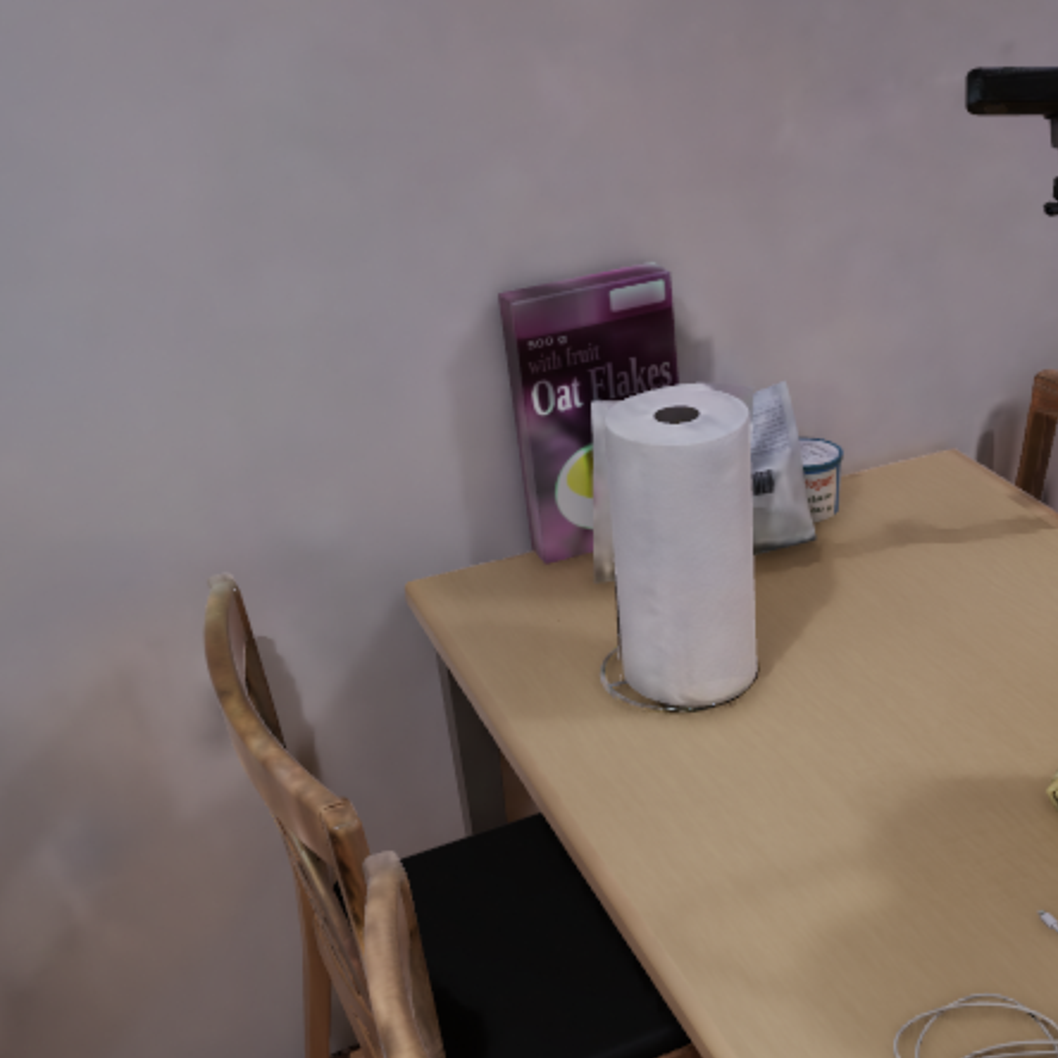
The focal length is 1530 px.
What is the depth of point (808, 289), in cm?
187.3
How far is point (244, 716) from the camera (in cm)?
133.6
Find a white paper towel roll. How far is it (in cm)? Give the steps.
Position in the image: (692, 527)
Edges: (677, 386), (683, 707)
Span in pixels = √((683 − 677)² + (707 − 386)²) = 321 px
True span ≈ 31.2 cm
Depth = focal length × true span / span in pixels = 1530 × 31.2 / 321 = 148.7 cm
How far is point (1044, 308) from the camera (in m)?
2.068
